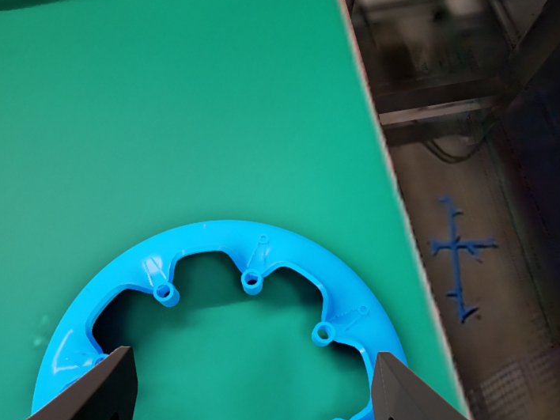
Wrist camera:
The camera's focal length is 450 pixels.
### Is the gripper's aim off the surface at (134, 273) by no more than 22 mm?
Nope

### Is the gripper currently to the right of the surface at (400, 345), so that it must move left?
Nope

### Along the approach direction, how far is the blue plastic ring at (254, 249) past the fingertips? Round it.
8 cm from the fingertips.

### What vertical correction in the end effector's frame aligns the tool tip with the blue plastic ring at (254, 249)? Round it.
The gripper should go 1 cm down.

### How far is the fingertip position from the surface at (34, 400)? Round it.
Distance is 11 cm.

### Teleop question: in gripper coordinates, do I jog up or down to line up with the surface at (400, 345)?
Move down.

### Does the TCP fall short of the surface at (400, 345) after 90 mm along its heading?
Nope

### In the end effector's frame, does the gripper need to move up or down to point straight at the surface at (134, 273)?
You'd move down.

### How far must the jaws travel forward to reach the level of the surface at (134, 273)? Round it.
Around 7 cm to go.

